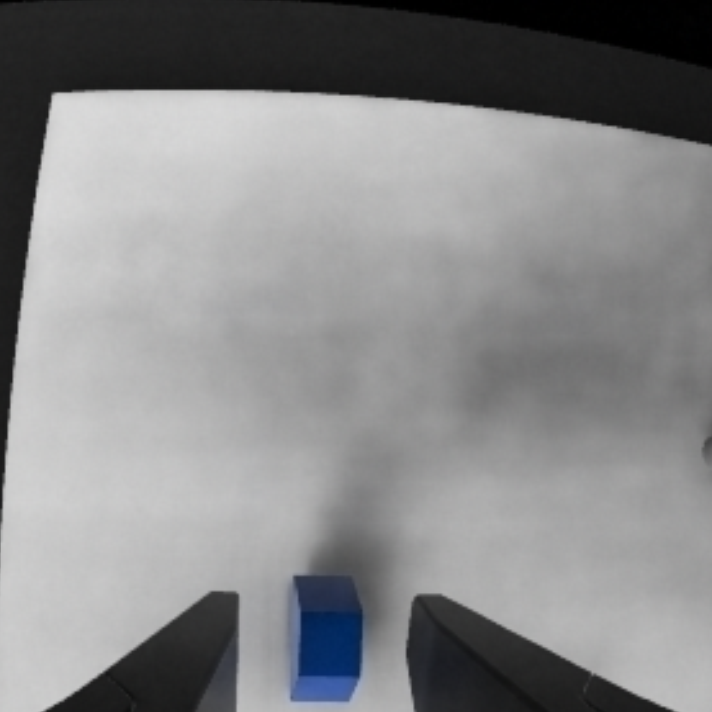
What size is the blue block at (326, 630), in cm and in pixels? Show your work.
True size ≈ 2.0 cm
Edge pixels: (326, 575), (326, 701)
Size in pixels = 701 - 575 = 126 px
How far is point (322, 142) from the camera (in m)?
0.154
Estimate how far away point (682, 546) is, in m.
0.142
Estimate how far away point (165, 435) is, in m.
0.144
